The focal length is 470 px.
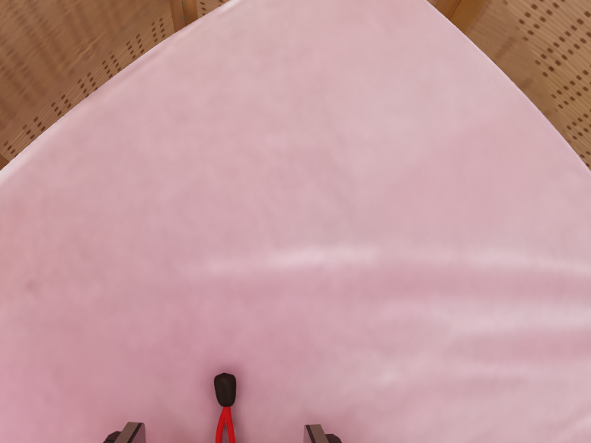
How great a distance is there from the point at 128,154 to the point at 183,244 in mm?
67

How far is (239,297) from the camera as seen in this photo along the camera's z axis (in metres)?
0.265

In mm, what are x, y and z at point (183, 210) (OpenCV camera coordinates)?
(-66, -6, 272)

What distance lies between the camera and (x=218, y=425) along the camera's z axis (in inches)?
9.61

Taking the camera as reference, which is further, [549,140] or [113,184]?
[549,140]

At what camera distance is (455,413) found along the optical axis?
0.265 metres

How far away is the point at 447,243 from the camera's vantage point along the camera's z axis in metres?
0.287

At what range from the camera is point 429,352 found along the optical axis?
0.889ft

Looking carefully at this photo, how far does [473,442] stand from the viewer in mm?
262

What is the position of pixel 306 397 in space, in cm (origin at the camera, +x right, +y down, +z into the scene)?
(0.8, 10.0, 25.7)

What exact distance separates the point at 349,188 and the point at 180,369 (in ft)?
0.480

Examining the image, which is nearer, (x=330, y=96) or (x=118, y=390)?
(x=118, y=390)

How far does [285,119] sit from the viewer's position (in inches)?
11.49

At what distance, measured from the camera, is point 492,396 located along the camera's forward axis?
27.0 centimetres

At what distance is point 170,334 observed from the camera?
25.6cm

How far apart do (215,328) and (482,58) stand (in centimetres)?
26.6

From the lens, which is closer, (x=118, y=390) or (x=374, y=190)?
(x=118, y=390)

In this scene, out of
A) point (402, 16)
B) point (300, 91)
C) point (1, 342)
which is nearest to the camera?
point (1, 342)

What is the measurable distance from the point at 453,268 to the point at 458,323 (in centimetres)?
3.4

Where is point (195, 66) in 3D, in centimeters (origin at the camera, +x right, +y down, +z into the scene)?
(-6.4, -10.1, 29.3)

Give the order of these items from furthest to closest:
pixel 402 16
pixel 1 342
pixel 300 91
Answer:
pixel 402 16
pixel 300 91
pixel 1 342

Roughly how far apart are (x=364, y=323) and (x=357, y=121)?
12.6cm

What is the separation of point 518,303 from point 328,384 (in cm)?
13.4
